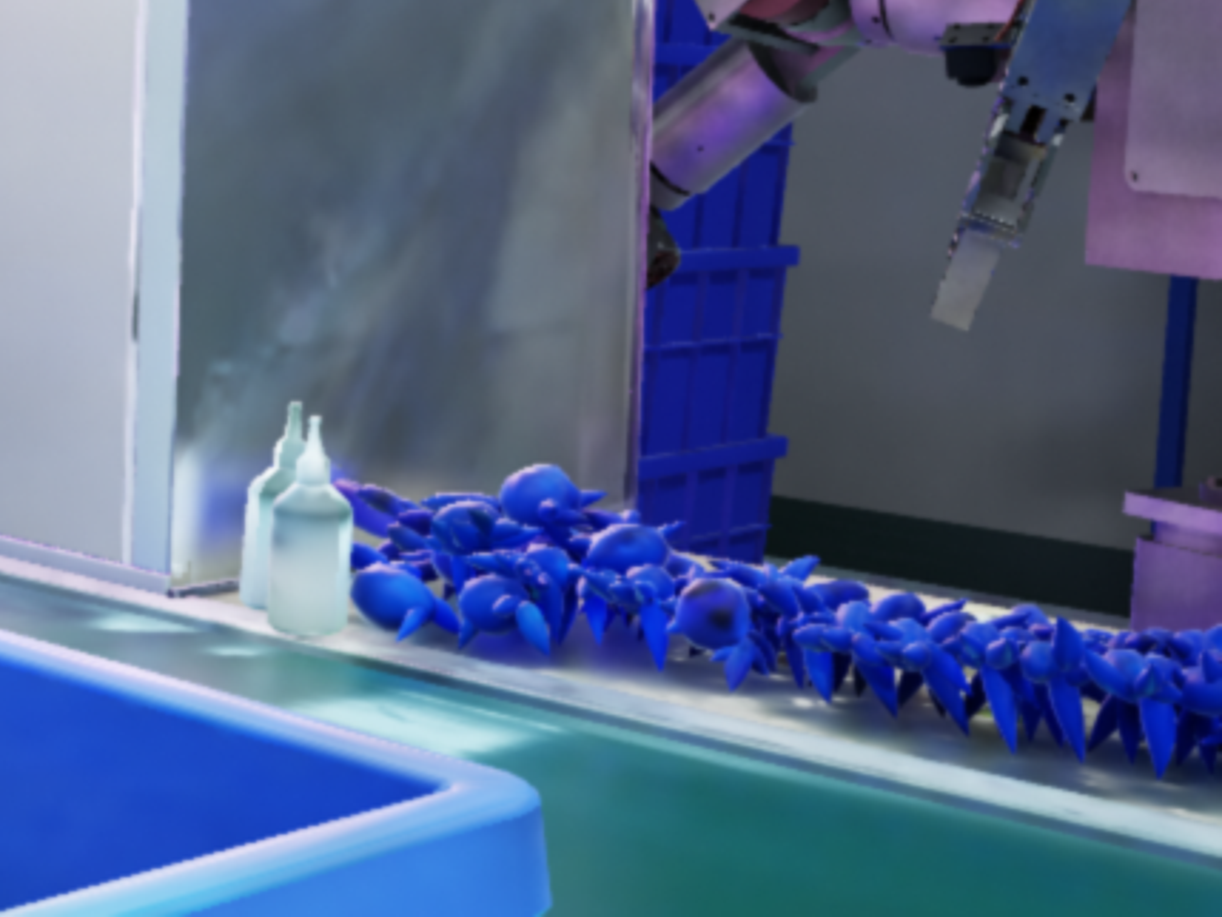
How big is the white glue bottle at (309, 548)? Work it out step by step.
Physical size ≈ 6.7 cm
Edges: (306, 634), (312, 487)
Apparent size = √((312 - 306)² + (634 - 487)²) = 147 px
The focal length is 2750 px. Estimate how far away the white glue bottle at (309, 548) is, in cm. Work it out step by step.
Depth = focal length × physical size / apparent size = 2750 × 6.7 / 147 = 125.3 cm
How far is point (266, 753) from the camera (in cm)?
65.0
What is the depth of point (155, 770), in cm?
67.9
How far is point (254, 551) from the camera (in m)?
1.304
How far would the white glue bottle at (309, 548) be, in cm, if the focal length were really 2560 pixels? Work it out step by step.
Depth = focal length × physical size / apparent size = 2560 × 6.7 / 147 = 116.7 cm
